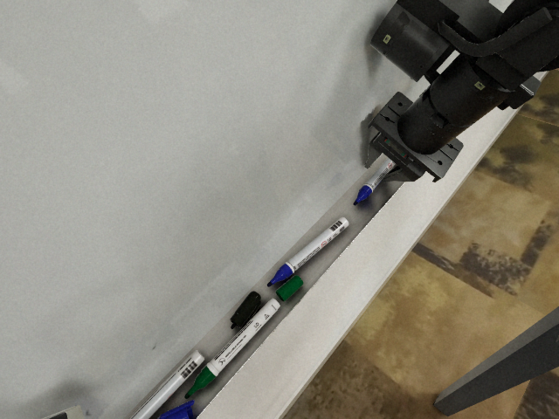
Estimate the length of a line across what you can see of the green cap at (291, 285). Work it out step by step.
Physical span: about 3.5 cm
Opposite edges: (278, 297), (301, 278)
Apparent span = sqrt((301 - 278)^2 + (297 - 278)^2) = 30 px
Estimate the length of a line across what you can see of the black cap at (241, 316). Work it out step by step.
Physical span: about 4.6 cm
Opposite edges: (232, 329), (258, 294)
Apparent span = sqrt((258 - 232)^2 + (329 - 294)^2) = 44 px
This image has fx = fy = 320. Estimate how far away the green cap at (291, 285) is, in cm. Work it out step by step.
Depth = focal length * physical span / apparent span = 320 * 3.5 / 30 = 37.3 cm
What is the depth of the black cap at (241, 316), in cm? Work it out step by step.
Depth = focal length * physical span / apparent span = 320 * 4.6 / 44 = 33.5 cm
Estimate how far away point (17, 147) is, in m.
0.149
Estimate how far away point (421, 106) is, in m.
0.324
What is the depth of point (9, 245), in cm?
16.6
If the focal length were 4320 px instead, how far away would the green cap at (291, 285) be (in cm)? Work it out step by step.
Depth = focal length * physical span / apparent span = 4320 * 3.5 / 30 = 504.0 cm
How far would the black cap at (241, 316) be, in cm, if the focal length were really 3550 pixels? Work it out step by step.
Depth = focal length * physical span / apparent span = 3550 * 4.6 / 44 = 371.1 cm
